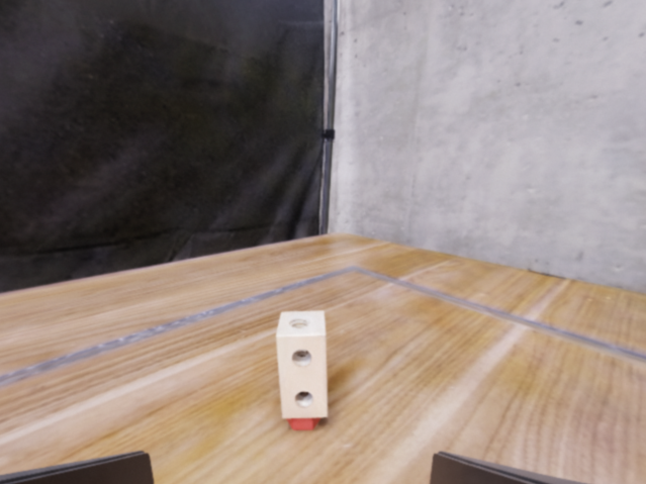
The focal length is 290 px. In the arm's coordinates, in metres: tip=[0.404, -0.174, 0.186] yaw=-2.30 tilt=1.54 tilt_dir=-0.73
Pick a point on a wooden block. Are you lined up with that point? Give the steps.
Wooden block: pixel (294, 345)
Going straight down, the gripper lands: below the picture
Offset right in the picture ≈ -0.006 m
Offset up in the picture ≈ 0.092 m
Picture right, in the arm's axes = (cos(yaw), sin(yaw)) = (cos(-2.30), sin(-2.30)) = (-0.666, -0.746)
Picture up, in the arm's axes = (-sin(yaw), cos(yaw)) = (0.746, -0.666)
Move = offset right × picture right + offset up × picture up = -0.006 × (-0.666, -0.746) + 0.092 × (0.746, -0.666) = (0.073, -0.057) m
Target = tip + move = (0.404, -0.174) + (0.073, -0.057) = (0.477, -0.231) m
Distance to move = √(0.073² + (-0.057)²) = 0.093 m
Lined up (within 0.02 m)? 0.093 ≥ 0.02, so no
